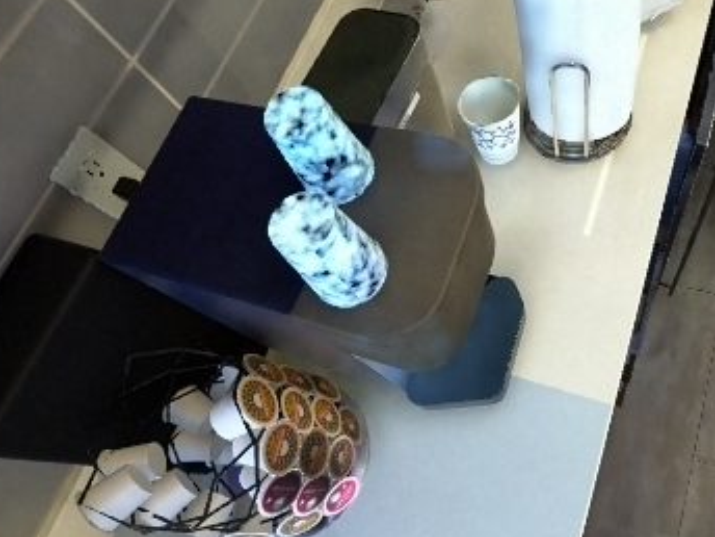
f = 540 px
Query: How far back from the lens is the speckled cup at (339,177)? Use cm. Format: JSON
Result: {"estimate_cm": 45.6}
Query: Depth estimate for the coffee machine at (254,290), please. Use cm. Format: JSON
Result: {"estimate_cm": 47.7}
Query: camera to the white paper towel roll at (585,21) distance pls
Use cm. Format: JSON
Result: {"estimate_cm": 54.9}
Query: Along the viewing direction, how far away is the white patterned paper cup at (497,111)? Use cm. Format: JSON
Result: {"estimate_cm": 79.2}
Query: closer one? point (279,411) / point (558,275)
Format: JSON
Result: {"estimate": "point (279,411)"}
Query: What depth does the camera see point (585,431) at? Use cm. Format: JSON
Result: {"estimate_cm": 61.6}
